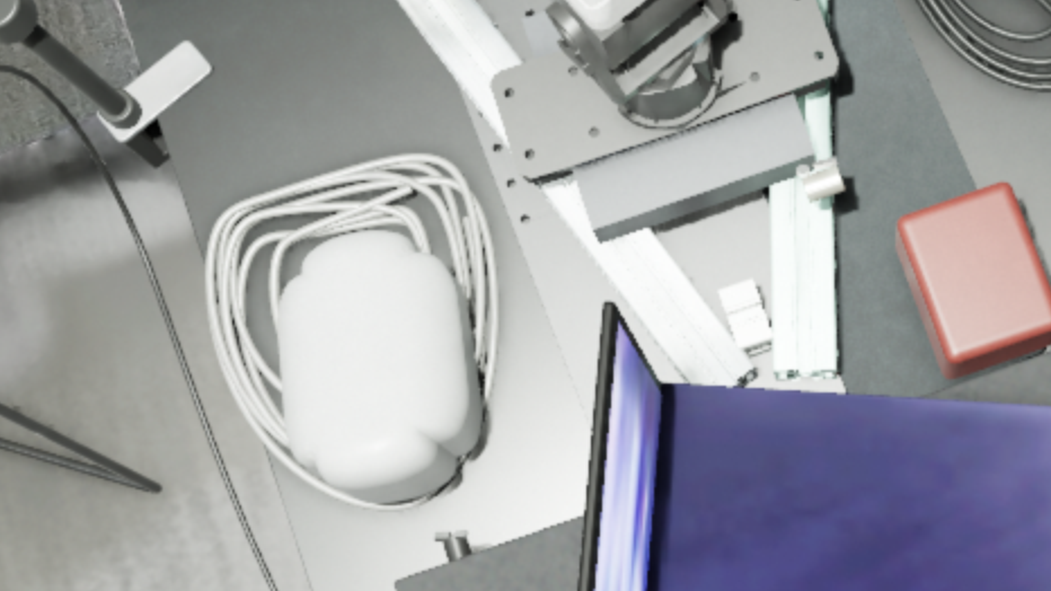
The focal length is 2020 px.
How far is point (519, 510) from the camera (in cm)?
124.8
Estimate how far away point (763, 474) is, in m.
1.113
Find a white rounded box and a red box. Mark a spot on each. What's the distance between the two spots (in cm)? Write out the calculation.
White rounded box: at (373, 289), depth ≈ 118.1 cm
Red box: at (961, 269), depth ≈ 119.3 cm
Gap in the image plane ≈ 34.5 cm
Depth gap = 119.3 − 118.1 = 1.2 cm
Straight-line distance = √(gap in the image plane² + depth gap²) = √(34.5² + 1.2²) = 34.5 cm
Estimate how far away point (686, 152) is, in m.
1.206
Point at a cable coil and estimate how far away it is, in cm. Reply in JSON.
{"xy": [224, 260], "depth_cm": 127.3}
